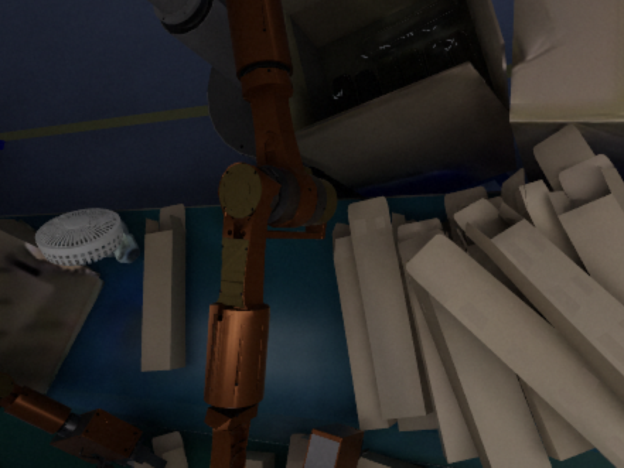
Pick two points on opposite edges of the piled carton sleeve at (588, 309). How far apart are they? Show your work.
Real size ≈ 6.8 cm
Edges: (564, 338), (605, 291)
Apparent size = √((605 − 564)² + (338 − 291)²) = 62 px
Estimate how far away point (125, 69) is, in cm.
224.3
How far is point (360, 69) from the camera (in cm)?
112.5
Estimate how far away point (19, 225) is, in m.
1.10
